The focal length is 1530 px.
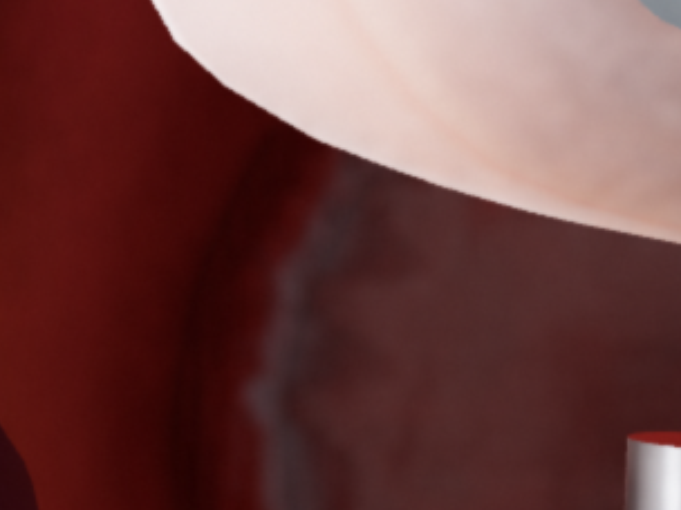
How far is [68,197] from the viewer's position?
9.28 inches

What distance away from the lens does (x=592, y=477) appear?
0.311 metres

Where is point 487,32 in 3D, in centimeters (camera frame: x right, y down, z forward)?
(0.9, -1.4, 9.3)

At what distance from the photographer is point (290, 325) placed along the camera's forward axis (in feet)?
1.065

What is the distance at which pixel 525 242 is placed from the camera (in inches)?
12.71

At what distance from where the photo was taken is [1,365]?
214mm

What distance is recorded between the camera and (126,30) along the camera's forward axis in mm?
235

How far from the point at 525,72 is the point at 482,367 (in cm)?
22.7

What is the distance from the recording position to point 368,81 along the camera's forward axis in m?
0.100

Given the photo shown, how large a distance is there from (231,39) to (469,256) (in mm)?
215

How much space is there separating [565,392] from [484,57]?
0.228 m

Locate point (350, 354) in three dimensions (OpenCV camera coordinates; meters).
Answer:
(0.002, 0.021, 0.323)

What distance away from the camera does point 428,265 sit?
0.325m

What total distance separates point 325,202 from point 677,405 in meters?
0.084

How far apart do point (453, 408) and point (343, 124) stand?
21.3 centimetres

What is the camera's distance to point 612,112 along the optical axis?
97 mm

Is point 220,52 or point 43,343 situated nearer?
point 220,52

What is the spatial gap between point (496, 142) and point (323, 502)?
227 millimetres

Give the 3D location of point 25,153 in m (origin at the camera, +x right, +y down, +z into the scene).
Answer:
(-0.045, -0.015, 0.216)
